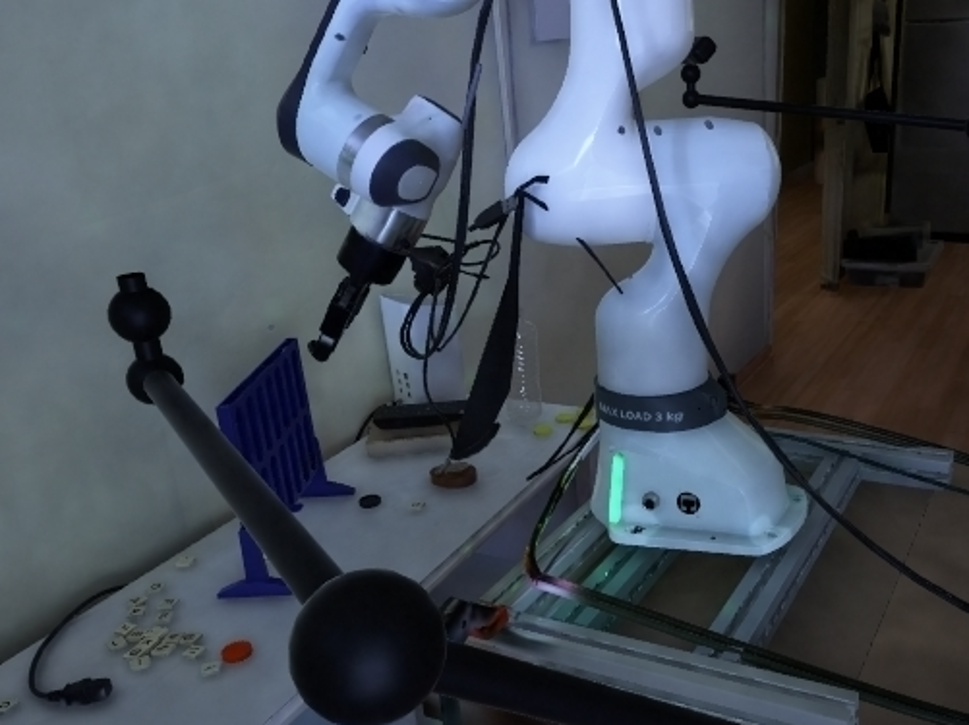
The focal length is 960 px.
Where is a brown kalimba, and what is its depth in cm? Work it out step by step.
Position in the image: (457, 470)
Opposite edges: (429, 473), (477, 473)
Apparent span = 477 − 429 = 48 px
True span ≈ 7.3 cm
Distance from the camera = focal length × true span / apparent span = 960 × 7.3 / 48 = 146.0 cm
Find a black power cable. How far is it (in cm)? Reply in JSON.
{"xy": [93, 691], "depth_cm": 98.4}
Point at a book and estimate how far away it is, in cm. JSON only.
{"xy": [387, 445], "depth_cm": 152.7}
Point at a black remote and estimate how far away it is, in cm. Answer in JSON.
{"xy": [401, 414], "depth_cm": 155.7}
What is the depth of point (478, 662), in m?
0.287
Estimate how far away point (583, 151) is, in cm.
83.0
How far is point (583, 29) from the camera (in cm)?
83.3
